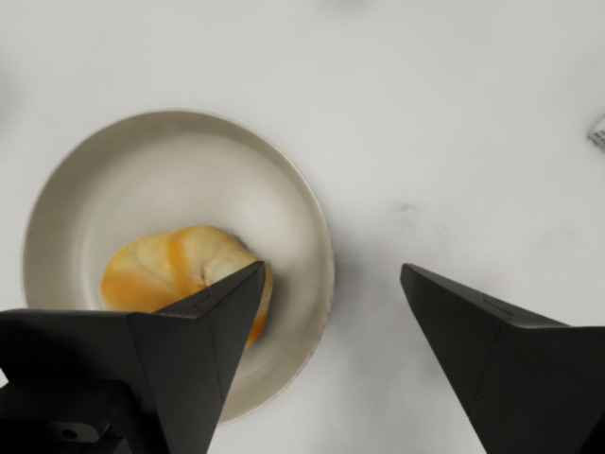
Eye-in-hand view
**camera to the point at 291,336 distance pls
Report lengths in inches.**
The depth is 6.3 in.

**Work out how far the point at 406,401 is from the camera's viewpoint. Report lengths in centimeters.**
About 16.3 cm from the camera.

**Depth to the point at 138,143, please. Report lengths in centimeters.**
I'd say 15.9 cm.

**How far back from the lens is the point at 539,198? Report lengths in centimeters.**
Close to 15.9 cm.

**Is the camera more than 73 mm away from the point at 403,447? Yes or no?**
yes

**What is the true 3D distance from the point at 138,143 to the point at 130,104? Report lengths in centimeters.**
~4.4 cm

